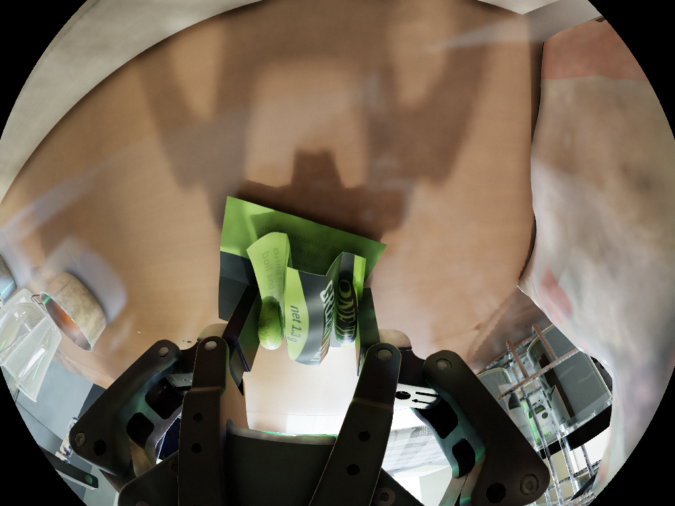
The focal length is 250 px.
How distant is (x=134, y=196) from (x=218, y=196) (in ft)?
0.17

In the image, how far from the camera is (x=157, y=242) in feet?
0.34

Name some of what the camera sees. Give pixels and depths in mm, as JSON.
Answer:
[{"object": "measuring cup", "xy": [82, 321], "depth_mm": 113}, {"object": "spice rack", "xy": [516, 365], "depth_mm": 163}]

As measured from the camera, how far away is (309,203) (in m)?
0.10

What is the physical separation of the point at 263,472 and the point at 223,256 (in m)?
0.09

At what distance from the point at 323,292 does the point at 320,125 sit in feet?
0.19

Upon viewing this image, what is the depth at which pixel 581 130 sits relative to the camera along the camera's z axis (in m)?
0.04

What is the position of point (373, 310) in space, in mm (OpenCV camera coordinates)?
(15, 24, 98)

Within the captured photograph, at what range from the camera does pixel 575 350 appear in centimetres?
9.5

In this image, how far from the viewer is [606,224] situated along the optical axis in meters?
0.04

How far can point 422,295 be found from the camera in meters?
0.12

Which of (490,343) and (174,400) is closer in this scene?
(174,400)

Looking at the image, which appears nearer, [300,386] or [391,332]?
[391,332]

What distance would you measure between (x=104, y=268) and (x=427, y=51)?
21.6cm

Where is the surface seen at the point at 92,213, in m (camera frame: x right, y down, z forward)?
(-0.146, -0.024, 0.093)

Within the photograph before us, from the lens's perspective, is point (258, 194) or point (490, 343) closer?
point (258, 194)

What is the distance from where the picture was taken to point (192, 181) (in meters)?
0.09

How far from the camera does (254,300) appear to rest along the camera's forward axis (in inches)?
4.09
